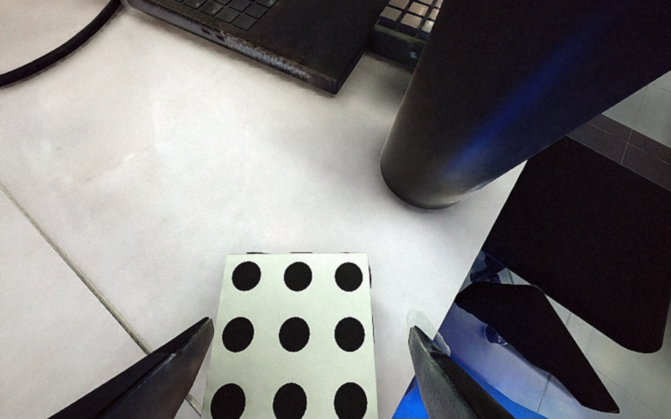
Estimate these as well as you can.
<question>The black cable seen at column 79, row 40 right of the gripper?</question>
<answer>No</answer>
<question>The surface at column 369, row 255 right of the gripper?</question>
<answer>Yes</answer>
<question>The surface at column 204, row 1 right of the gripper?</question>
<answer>No</answer>
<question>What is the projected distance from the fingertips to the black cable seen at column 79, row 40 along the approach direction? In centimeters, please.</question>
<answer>15.6cm</answer>
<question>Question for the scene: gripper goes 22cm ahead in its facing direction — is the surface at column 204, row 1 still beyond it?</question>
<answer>No</answer>
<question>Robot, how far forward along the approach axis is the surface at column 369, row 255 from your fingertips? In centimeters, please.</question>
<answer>5.1cm</answer>
